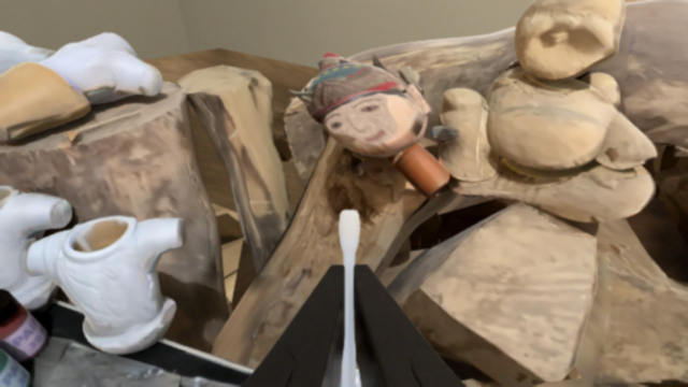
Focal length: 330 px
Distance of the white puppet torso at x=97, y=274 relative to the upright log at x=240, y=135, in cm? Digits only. 23.7
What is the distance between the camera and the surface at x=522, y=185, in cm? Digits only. 26.6
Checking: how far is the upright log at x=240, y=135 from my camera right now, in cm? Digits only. 42.9
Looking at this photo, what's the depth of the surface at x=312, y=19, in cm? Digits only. 181.9
